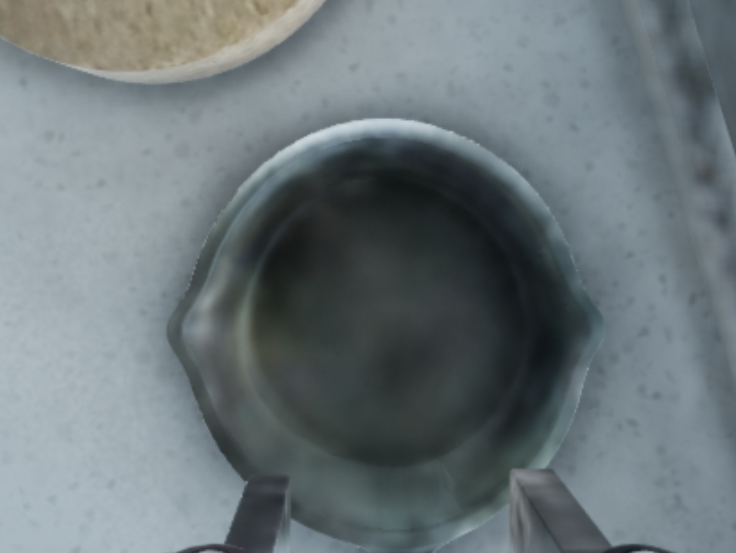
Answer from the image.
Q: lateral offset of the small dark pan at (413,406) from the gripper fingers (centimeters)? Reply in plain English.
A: The lateral move that lines the hand up with the small dark pan at (413,406) is 0.7 cm to the right.
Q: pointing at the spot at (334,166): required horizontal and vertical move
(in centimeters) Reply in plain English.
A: For the TCP to aim directly at the spot at (334,166), the required in-plane correction is 1.3 cm to the left and 6.2 cm up.
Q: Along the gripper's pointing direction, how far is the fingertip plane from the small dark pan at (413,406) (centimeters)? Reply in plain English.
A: The remaining forward travel before the fingers are even with the small dark pan at (413,406) is 7.6 cm.
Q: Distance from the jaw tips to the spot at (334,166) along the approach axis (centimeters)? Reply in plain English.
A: Along where the gripper points, the separation between its tips and the spot at (334,166) is 7.0 cm.
